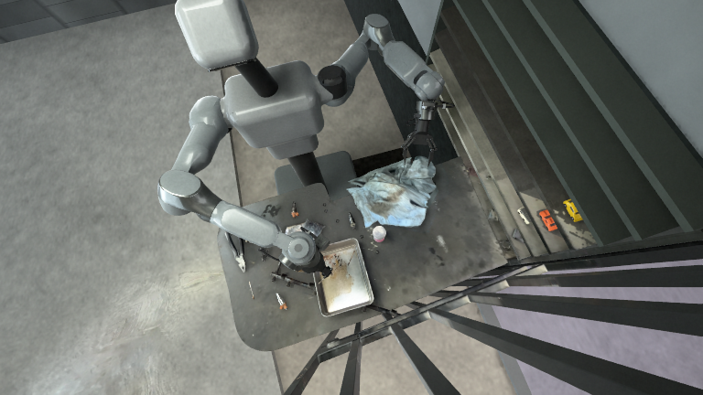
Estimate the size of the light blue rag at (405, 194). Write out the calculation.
Physical size ≈ 33.9 cm
Edges: (360, 211), (435, 184)
Apparent size = √((435 − 360)² + (211 − 184)²) = 80 px
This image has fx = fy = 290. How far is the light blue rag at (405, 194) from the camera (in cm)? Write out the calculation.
Distance = focal length × physical size ÷ apparent size = 290 × 33.9 ÷ 80 = 122.9 cm
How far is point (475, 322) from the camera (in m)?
0.59
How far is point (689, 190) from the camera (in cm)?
54.2
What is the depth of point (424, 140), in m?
1.09
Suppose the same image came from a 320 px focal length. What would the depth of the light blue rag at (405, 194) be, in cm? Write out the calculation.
Distance = focal length × physical size ÷ apparent size = 320 × 33.9 ÷ 80 = 135.6 cm
